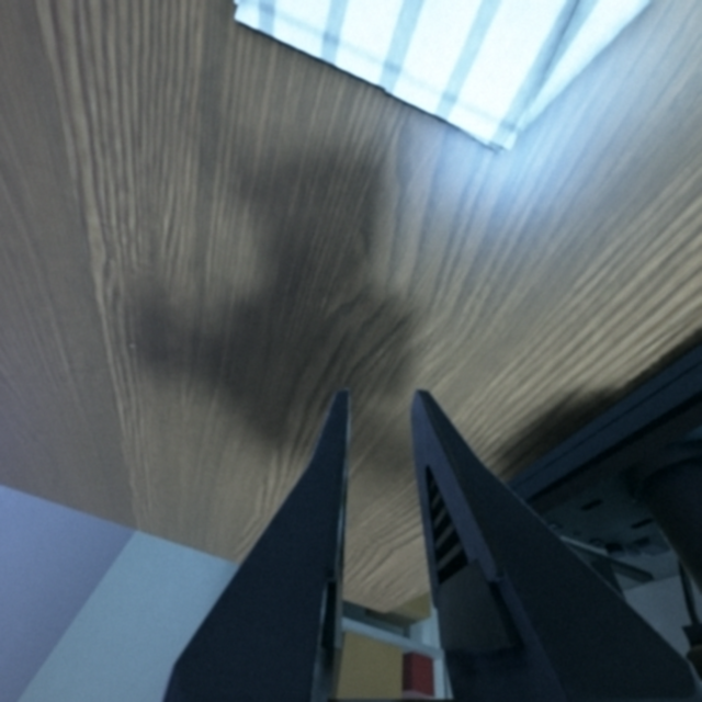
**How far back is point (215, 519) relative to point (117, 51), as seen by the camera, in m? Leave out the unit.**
0.284

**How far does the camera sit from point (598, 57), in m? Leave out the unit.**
0.115

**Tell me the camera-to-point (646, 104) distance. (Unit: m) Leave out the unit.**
0.120

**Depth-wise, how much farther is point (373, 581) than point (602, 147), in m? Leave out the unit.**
0.332

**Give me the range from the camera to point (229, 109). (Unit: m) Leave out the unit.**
0.144

